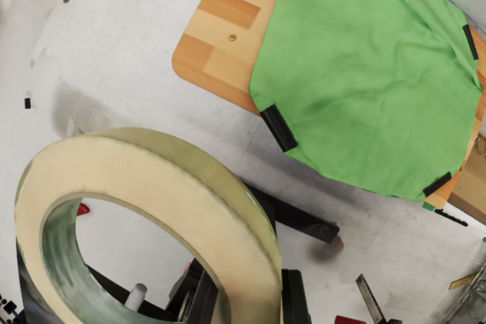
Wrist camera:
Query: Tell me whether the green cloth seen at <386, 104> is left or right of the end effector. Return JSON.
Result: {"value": "right"}
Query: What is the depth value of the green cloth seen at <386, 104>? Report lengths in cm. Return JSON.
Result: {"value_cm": 27.0}
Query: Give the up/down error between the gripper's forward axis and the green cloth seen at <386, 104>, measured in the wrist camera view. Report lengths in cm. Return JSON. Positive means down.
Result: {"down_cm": -6.4}
